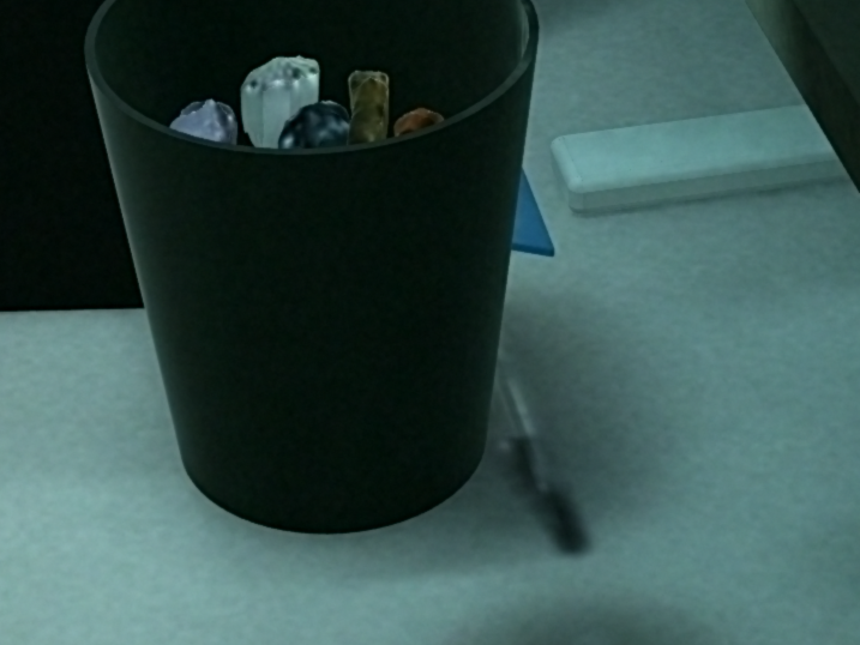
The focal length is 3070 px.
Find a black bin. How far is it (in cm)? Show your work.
Position in the image: (367, 193)
Endpoints: (119, 202), (510, 252)
Size in the image = √((510 − 119)² + (252 − 202)²) = 394 px
Actual size ≈ 23.5 cm
Depth = focal length × actual size ÷ size in the image = 3070 × 23.5 ÷ 394 = 183.1 cm
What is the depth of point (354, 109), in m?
1.89
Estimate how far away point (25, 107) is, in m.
2.02
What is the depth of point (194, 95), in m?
1.94
